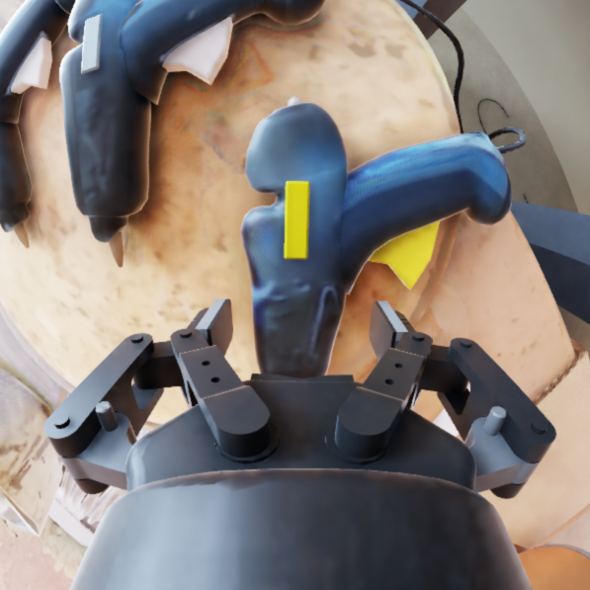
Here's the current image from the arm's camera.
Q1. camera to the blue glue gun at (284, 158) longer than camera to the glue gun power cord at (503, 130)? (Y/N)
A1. N

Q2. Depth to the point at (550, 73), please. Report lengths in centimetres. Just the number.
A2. 69.3

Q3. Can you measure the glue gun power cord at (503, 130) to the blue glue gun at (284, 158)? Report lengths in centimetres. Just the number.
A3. 17.1

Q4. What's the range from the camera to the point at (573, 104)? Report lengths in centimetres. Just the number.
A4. 72.6

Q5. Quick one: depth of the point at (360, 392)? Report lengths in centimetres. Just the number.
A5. 6.9

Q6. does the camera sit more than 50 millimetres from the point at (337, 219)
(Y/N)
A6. Y

